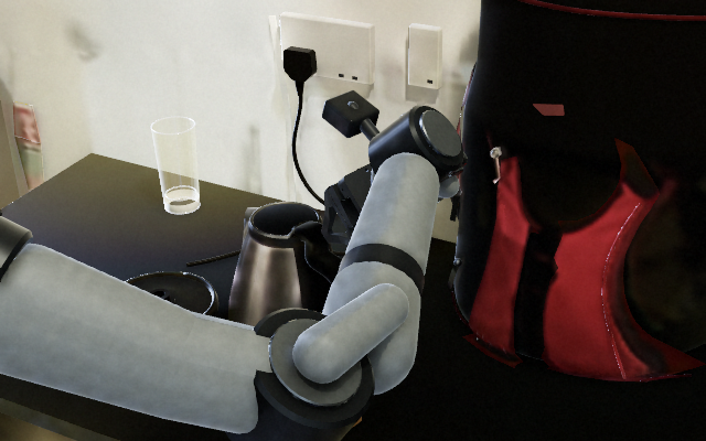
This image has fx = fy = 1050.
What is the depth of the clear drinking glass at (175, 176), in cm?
163.0
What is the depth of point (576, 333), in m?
1.213
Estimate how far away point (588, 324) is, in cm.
120.6
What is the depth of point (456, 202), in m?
1.325
